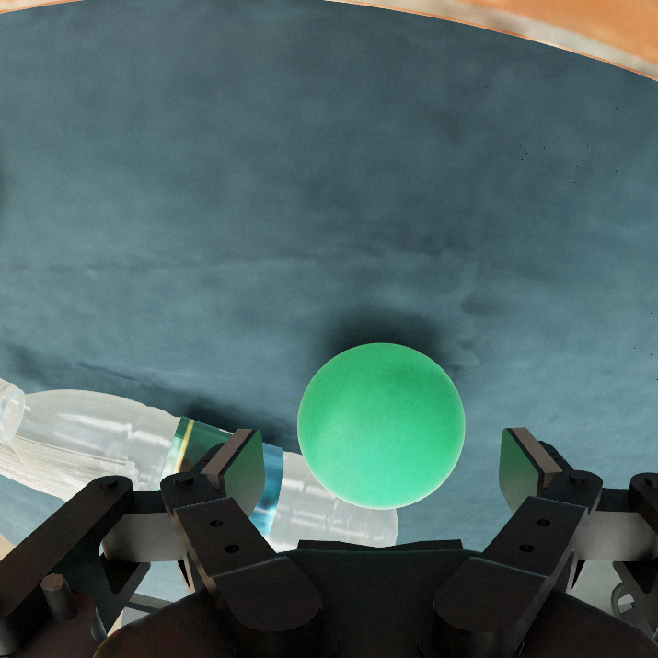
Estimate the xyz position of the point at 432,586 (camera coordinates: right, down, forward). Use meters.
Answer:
(0.016, 0.042, 0.065)

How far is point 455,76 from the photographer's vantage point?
111 mm

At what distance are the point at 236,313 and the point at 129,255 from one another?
0.048m

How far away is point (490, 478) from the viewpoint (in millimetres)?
254

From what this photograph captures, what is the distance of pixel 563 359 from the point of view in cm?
18.2

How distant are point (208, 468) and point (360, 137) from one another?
0.101m

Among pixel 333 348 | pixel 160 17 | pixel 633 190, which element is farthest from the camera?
pixel 333 348

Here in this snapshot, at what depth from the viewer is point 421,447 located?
0.141m

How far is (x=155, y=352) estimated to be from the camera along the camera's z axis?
7.88 inches

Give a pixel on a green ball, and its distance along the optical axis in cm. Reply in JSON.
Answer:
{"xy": [378, 442], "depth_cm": 14.0}

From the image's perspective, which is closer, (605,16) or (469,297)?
(605,16)

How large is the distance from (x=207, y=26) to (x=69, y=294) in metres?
0.127

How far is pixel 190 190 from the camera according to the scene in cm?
14.3

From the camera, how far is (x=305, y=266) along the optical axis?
0.161 meters

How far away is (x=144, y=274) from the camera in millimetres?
169

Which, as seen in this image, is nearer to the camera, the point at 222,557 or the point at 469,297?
the point at 222,557

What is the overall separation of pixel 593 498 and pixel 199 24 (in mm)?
154

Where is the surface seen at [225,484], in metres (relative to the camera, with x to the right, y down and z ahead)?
(-0.027, 0.039, 0.111)
